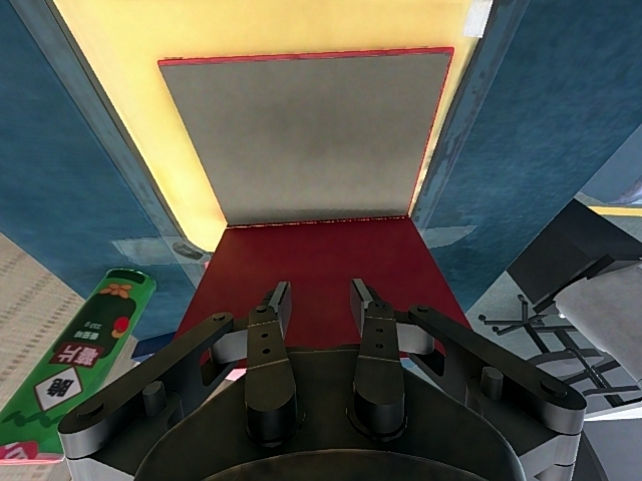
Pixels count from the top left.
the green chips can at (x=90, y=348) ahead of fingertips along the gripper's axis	9.7 cm
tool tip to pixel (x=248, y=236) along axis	11.3 cm
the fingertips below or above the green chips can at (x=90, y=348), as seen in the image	above
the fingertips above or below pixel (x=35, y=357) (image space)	above
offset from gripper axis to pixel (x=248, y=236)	left by 8.1 cm; up by 2.2 cm
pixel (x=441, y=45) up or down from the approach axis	up
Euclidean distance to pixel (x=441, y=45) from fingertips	20.7 cm
